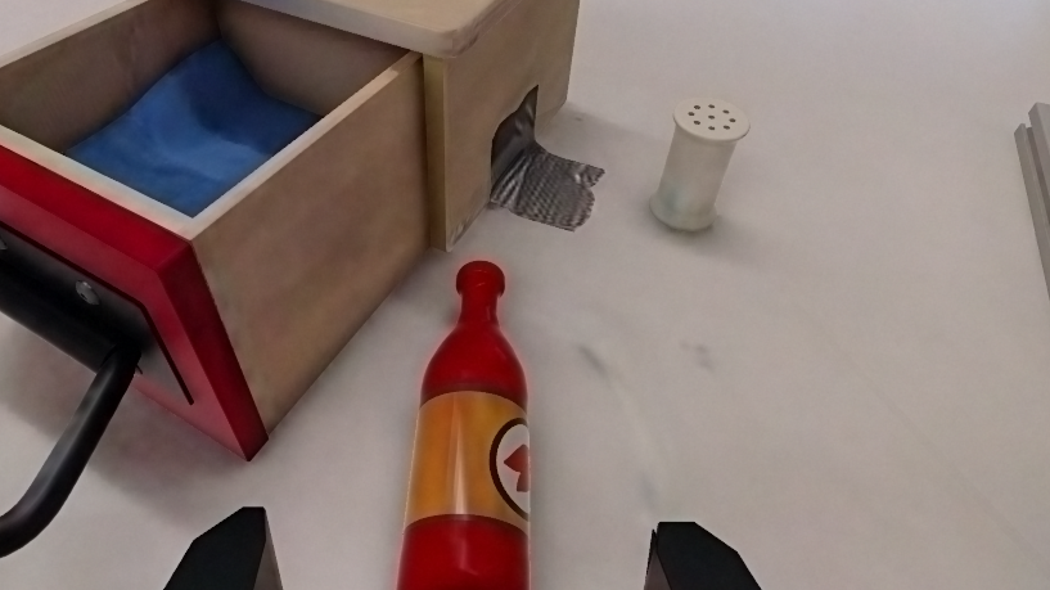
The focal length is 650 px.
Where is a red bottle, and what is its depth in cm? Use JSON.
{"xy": [447, 570], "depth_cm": 14.9}
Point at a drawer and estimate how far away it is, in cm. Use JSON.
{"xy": [43, 228], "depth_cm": 16.4}
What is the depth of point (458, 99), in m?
0.223
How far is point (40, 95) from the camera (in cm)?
21.4
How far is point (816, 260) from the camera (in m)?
0.269
